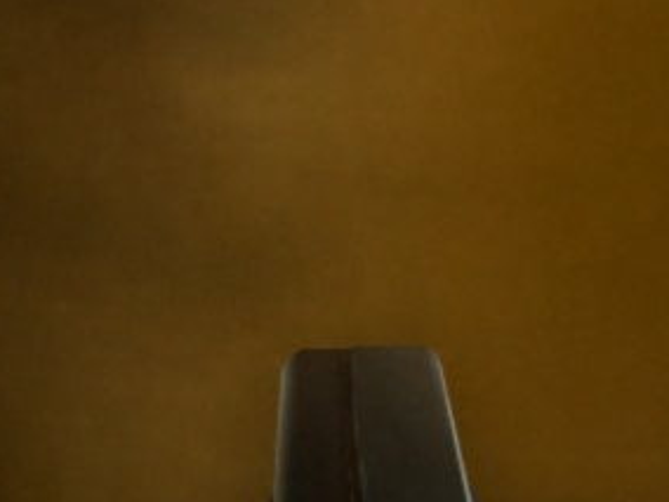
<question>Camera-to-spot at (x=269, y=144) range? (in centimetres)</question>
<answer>17.2 centimeters from the camera.</answer>
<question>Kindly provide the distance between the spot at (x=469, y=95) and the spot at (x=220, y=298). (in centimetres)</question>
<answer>Just about 5.1 centimeters.</answer>
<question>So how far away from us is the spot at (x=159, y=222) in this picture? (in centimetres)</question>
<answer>Depth: 15.7 centimeters.</answer>
